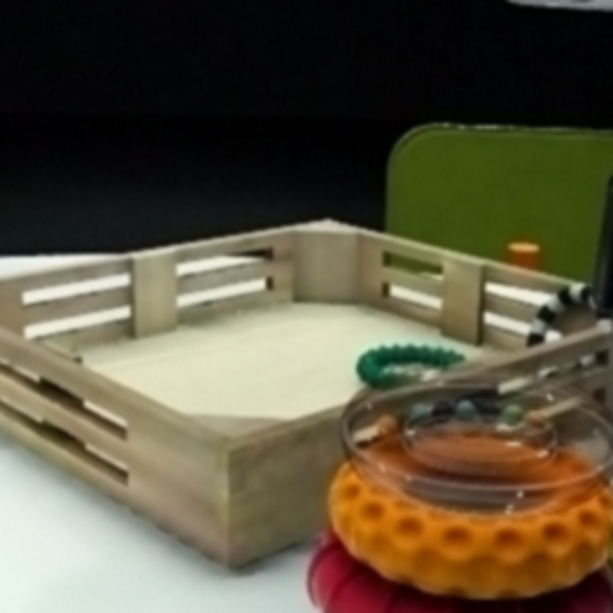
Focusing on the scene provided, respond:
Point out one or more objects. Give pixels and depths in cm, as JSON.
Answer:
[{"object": "clear ring", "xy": [399, 434], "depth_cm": 33.9}, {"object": "wooden crate", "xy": [227, 432], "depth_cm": 46.5}]

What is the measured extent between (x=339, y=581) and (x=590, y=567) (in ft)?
0.238

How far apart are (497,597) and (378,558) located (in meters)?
0.035

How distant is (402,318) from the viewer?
2.604ft

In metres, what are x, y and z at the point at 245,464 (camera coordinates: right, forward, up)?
(-0.023, 0.456, -0.059)

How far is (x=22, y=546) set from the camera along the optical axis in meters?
0.487

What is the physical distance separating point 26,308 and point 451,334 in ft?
0.836

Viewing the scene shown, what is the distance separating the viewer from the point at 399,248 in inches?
30.67

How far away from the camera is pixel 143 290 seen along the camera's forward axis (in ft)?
2.414

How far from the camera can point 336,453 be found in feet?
1.597

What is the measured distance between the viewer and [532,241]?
5.792ft

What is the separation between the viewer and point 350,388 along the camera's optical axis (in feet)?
2.175

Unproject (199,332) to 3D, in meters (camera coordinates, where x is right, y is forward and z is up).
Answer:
(-0.067, 0.758, -0.016)

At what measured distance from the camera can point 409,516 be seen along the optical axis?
33.9 centimetres
